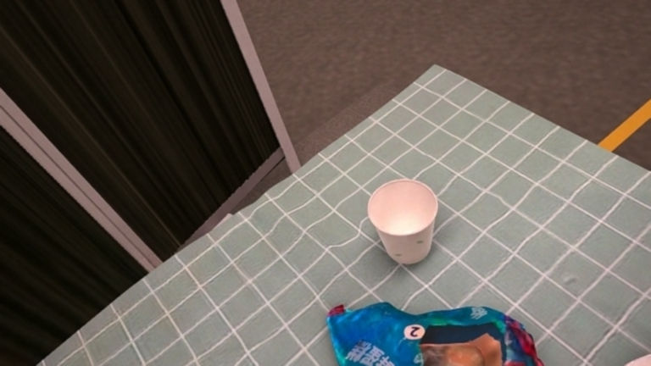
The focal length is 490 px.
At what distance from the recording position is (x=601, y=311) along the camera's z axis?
473 mm

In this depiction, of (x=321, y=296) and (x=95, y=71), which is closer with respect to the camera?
(x=321, y=296)

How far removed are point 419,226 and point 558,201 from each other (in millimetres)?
163

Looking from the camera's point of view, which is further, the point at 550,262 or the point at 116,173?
the point at 116,173

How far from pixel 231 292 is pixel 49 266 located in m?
0.571

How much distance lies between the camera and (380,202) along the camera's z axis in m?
0.537

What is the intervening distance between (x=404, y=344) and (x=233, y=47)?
0.995 meters

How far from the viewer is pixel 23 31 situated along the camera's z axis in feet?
2.898

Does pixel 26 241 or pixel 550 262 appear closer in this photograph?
pixel 550 262

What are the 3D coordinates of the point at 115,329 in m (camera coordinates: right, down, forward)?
(-0.250, 0.174, 0.578)

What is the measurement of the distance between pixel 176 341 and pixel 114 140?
697 mm

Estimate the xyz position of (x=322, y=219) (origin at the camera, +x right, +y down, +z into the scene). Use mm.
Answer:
(-4, 47, 615)

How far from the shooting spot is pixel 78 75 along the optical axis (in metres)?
0.990

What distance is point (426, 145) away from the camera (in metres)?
0.656

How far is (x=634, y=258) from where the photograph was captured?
49.8cm

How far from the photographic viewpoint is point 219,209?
1.456 meters

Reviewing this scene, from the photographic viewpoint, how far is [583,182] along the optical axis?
1.863 feet

